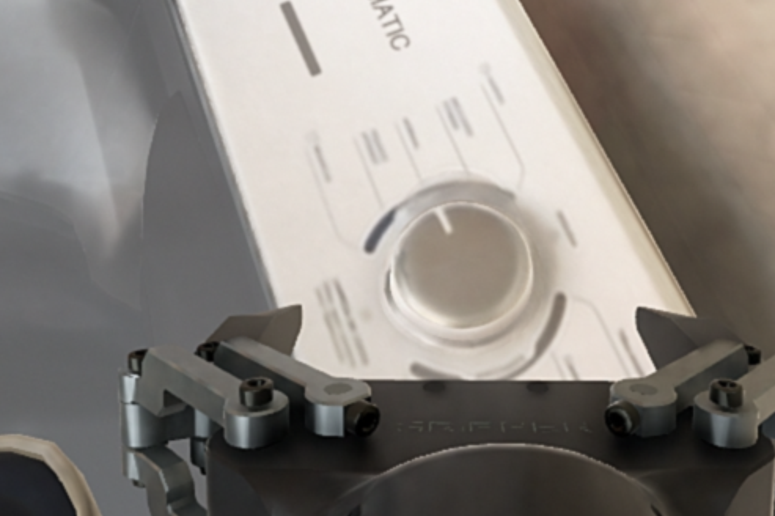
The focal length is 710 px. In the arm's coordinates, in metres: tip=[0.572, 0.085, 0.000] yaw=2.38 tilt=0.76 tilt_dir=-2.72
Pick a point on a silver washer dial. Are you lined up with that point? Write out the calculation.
Silver washer dial: at (456, 254)
Spot straight below the gripper: (397, 375)
Offset right in the picture ≈ 0.013 m
Offset up in the picture ≈ 0.043 m
Picture right, in the arm's axes = (cos(yaw), sin(yaw)) = (cos(2.38), sin(2.38)) = (-0.724, 0.690)
Picture up, in the arm's axes = (-sin(yaw), cos(yaw)) = (-0.690, -0.724)
Move = offset right × picture right + offset up × picture up = 0.013 × (-0.724, 0.690) + 0.043 × (-0.690, -0.724) = (-0.039, -0.022) m
Goal = tip + move = (0.572, 0.085) + (-0.039, -0.022) = (0.533, 0.063) m
Distance to move = √((-0.039)² + (-0.022)²) = 0.045 m
Lined up (within 0.02 m)? 0.045 ≥ 0.02, so no
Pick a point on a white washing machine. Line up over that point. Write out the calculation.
White washing machine: at (299, 30)
Spot straight below the gripper: (397, 375)
Offset right in the picture ≈ -0.062 m
Offset up in the picture ≈ 0.172 m
Picture right, in the arm's axes = (cos(yaw), sin(yaw)) = (cos(2.38), sin(2.38)) = (-0.724, 0.690)
Picture up, in the arm's axes = (-sin(yaw), cos(yaw)) = (-0.690, -0.724)
Move = offset right × picture right + offset up × picture up = -0.062 × (-0.724, 0.690) + 0.172 × (-0.690, -0.724) = (-0.074, -0.167) m
Goal = tip + move = (0.572, 0.085) + (-0.074, -0.167) = (0.498, -0.082) m
Distance to move = √((-0.074)² + (-0.167)²) = 0.183 m
Already lined up (within 0.02 m)? 0.183 ≥ 0.02, so no
